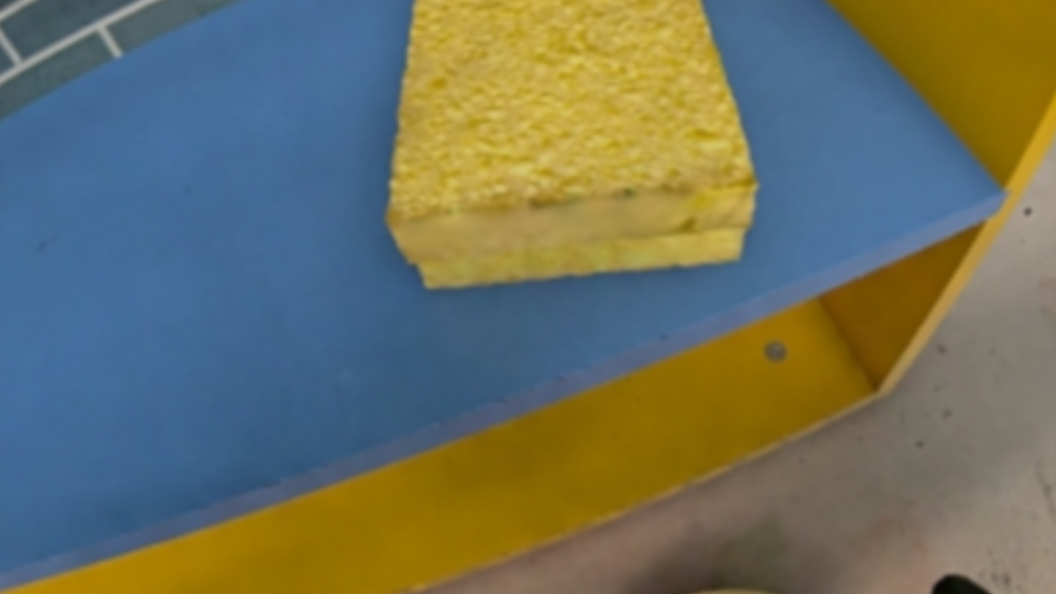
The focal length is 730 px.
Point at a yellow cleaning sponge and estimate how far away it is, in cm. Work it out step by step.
Location: (581, 6)
Edges: (401, 95), (720, 60)
Size in pixels = √((720 − 401)² + (95 − 60)²) = 321 px
True size ≈ 7.5 cm
Depth = focal length × true size ÷ size in pixels = 730 × 7.5 ÷ 321 = 17.1 cm
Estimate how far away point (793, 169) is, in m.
0.179
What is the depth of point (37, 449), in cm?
15.8
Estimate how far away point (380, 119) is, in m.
0.205
